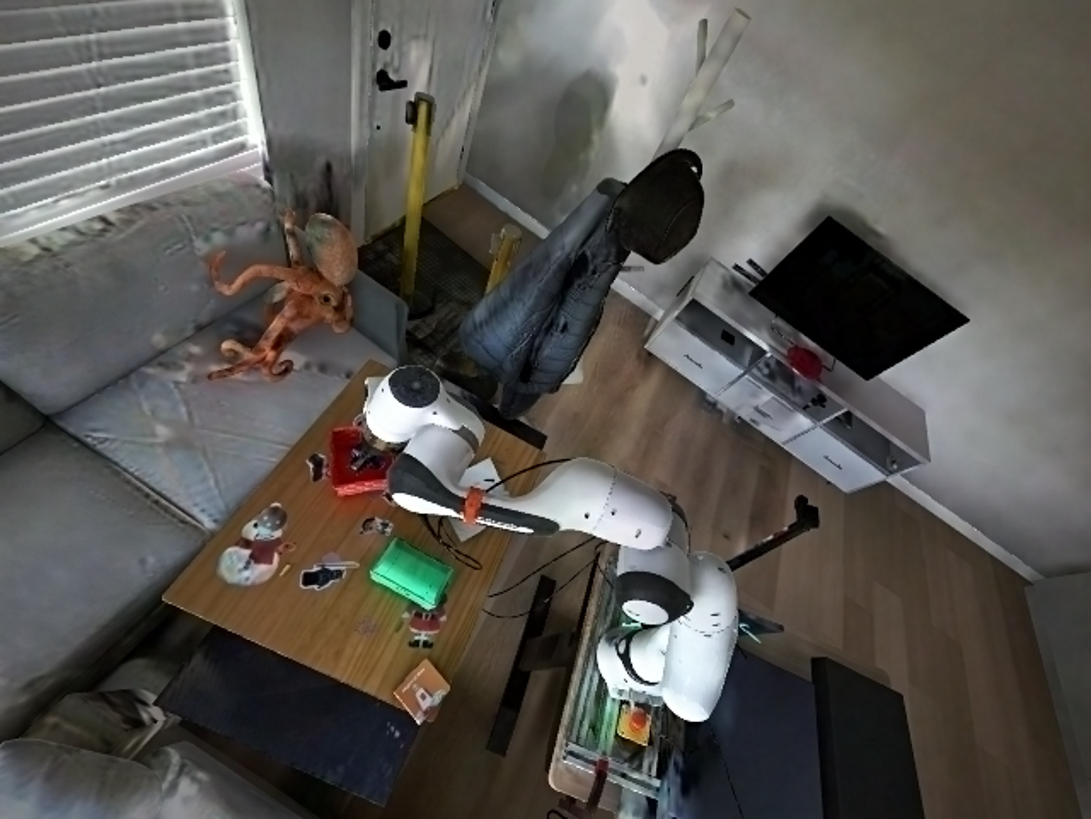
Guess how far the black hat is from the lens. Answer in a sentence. It's 92.8 centimetres away.
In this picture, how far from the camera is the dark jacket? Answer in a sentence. The dark jacket sits about 136.5 centimetres away.
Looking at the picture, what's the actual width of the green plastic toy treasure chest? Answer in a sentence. I'd say 9.1 centimetres.
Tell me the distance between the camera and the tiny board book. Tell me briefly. 76.1 centimetres from the camera.
